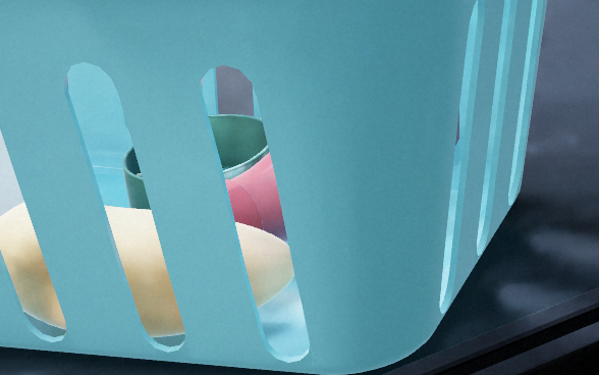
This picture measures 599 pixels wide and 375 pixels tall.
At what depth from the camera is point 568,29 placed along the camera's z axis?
24.52 inches

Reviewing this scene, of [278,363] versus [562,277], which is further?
[562,277]

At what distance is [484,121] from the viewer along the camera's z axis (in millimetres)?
423

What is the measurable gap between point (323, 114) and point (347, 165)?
0.56 inches

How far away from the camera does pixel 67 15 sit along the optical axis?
0.374 m

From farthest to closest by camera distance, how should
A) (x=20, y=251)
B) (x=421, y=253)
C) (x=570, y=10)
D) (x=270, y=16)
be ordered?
1. (x=570, y=10)
2. (x=20, y=251)
3. (x=421, y=253)
4. (x=270, y=16)

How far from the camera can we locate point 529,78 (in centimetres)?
47.0

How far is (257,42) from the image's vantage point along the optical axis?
1.185 feet

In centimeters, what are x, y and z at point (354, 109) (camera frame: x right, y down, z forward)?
(1.1, -1.6, 37.0)

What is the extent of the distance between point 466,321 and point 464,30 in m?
0.087

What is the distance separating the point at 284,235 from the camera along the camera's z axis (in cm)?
46.7

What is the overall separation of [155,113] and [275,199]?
8.6cm

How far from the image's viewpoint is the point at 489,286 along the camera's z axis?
1.490 feet

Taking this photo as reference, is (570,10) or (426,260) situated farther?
(570,10)

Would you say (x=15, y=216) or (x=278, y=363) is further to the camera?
(x=15, y=216)

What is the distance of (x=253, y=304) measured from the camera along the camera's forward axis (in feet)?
1.335

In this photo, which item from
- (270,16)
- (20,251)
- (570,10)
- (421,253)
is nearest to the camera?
(270,16)

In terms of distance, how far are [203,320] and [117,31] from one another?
0.078 meters

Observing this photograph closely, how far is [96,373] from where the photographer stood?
43.8cm

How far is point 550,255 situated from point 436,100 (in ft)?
0.325

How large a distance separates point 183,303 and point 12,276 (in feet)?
0.181

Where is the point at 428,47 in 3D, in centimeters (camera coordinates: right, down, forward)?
(2.7, -2.9, 37.1)

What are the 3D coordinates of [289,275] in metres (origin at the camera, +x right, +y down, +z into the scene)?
(-0.002, 0.021, 0.434)
